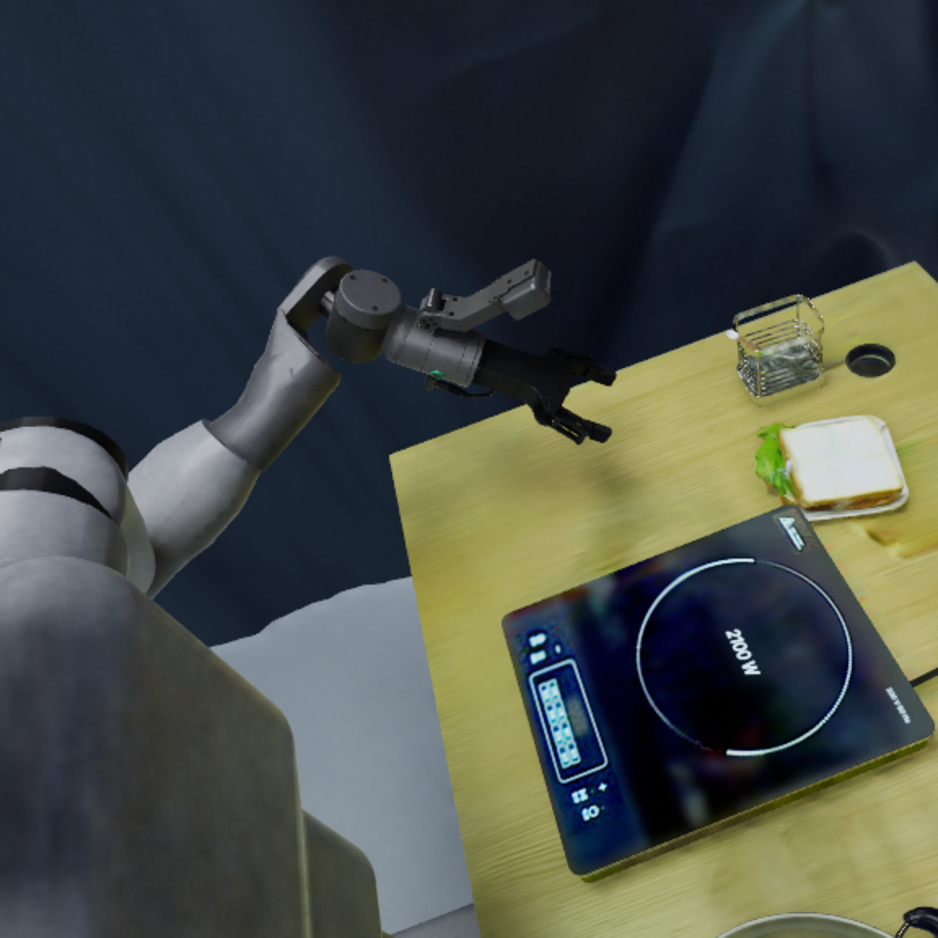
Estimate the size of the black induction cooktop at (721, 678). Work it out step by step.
Real span: about 34.7 cm
Opposite edges: (537, 753), (869, 620)
Span in pixels = sqrt((869 - 537)^2 + (753 - 620)^2) = 358 px
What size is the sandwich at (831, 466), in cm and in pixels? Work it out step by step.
Real span: about 15.4 cm
Opposite edges: (755, 471), (893, 463)
Span in pixels = sqrt((893 - 755)^2 + (471 - 463)^2) = 138 px
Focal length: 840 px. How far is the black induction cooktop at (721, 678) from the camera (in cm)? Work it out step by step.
Depth = focal length * real span / span in pixels = 840 * 34.7 / 358 = 81.4 cm
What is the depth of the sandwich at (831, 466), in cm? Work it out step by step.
Depth = focal length * real span / span in pixels = 840 * 15.4 / 138 = 93.7 cm
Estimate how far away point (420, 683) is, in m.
1.795
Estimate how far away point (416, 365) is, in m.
0.815
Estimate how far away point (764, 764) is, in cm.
75.3
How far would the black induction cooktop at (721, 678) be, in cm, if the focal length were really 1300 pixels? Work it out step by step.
Depth = focal length * real span / span in pixels = 1300 * 34.7 / 358 = 126.0 cm
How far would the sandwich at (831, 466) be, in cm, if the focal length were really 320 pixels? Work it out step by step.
Depth = focal length * real span / span in pixels = 320 * 15.4 / 138 = 35.7 cm
